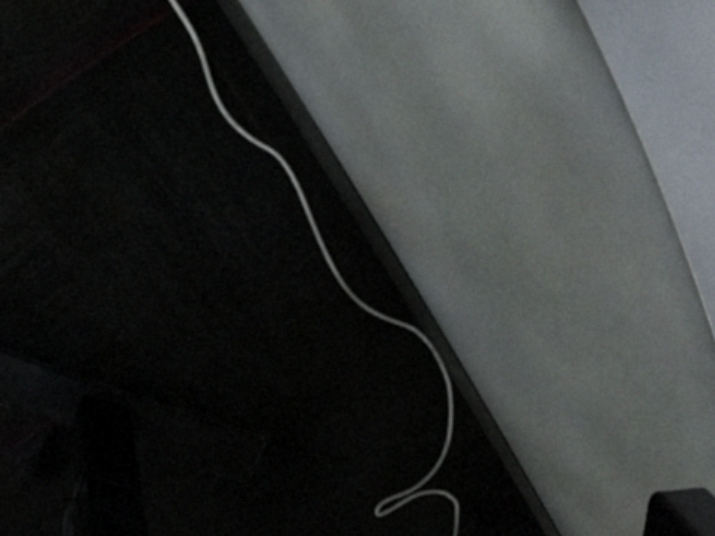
the point at (x=457, y=188) depth: 32.7 inches
camera range to the point at (x=113, y=323): 47.2 inches
d(the point at (x=338, y=268), the point at (x=48, y=406)): 21.6 inches
the point at (x=38, y=283) depth estimate: 44.9 inches
sensor-to-point at (x=48, y=406) distance: 43.5 inches
farther from camera (the point at (x=338, y=268) vs the point at (x=535, y=194)): the point at (x=338, y=268)
